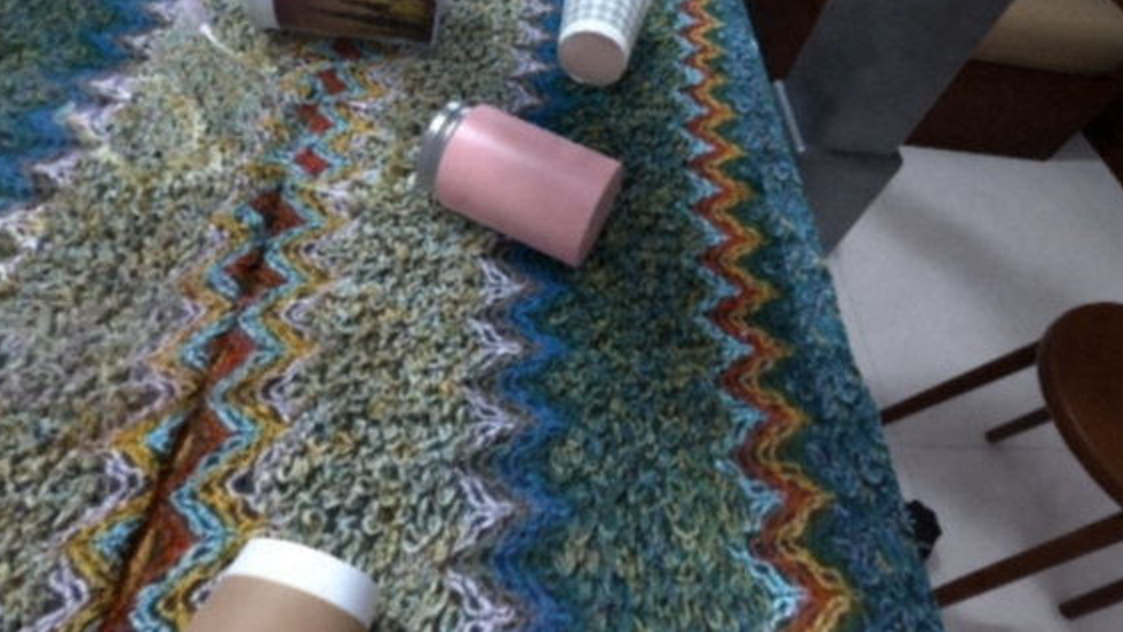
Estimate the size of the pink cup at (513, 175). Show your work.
True size ≈ 12.0 cm
Edges: (424, 135), (606, 218)
Apparent size = √((606 − 424)² + (218 − 135)²) = 200 px
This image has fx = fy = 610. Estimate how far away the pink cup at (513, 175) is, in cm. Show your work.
Distance from the camera = focal length × true size ÷ apparent size = 610 × 12.0 ÷ 200 = 36.6 cm
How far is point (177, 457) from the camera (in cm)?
27.9
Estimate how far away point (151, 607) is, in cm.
24.2
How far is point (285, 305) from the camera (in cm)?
32.7
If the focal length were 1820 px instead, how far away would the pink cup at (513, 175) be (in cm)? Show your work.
Distance from the camera = focal length × true size ÷ apparent size = 1820 × 12.0 ÷ 200 = 109.2 cm
